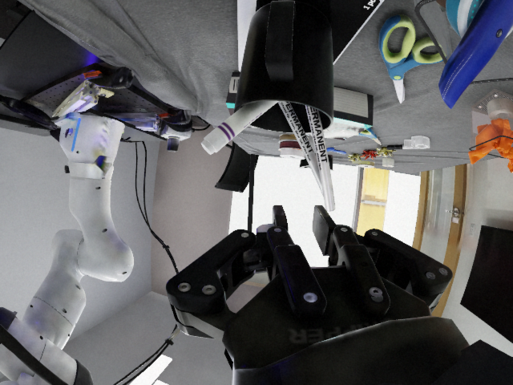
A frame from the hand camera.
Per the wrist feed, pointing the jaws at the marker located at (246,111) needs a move up.
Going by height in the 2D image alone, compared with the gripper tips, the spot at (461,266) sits lower.
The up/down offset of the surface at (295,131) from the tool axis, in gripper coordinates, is 0.061 m up.
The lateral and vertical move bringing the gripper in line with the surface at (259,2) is 0.030 m left and 0.184 m up.
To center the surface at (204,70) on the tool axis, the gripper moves 0.118 m left and 0.154 m up.
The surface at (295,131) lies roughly 0.082 m from the fingertips.
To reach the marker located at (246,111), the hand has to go left.
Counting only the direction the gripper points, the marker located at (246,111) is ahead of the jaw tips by 0.021 m.
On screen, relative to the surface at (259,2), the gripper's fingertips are lower.
